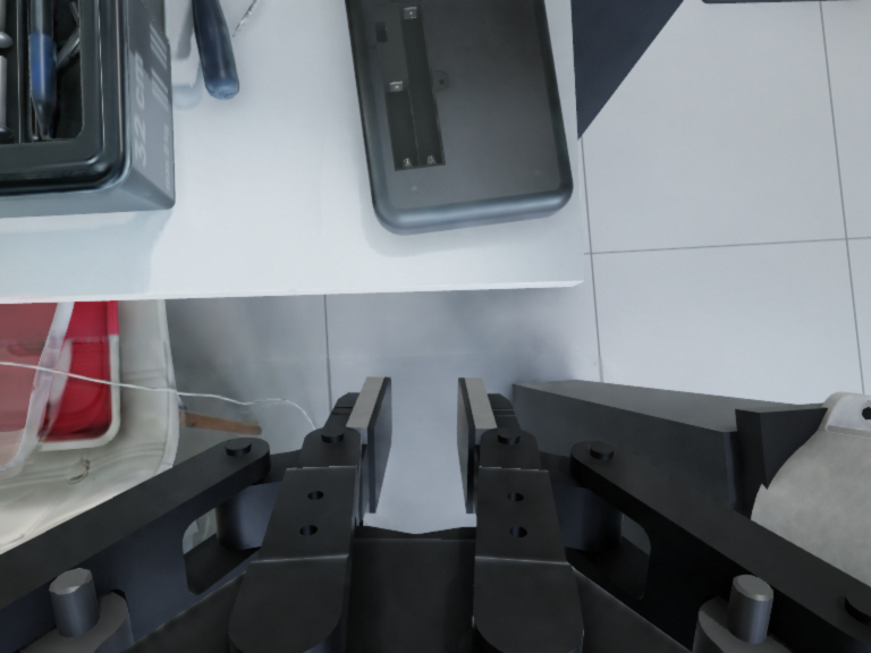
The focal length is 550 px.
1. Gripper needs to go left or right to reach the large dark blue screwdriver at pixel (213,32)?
left
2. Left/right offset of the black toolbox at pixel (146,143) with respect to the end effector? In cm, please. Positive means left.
16.6
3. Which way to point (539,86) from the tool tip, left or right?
right
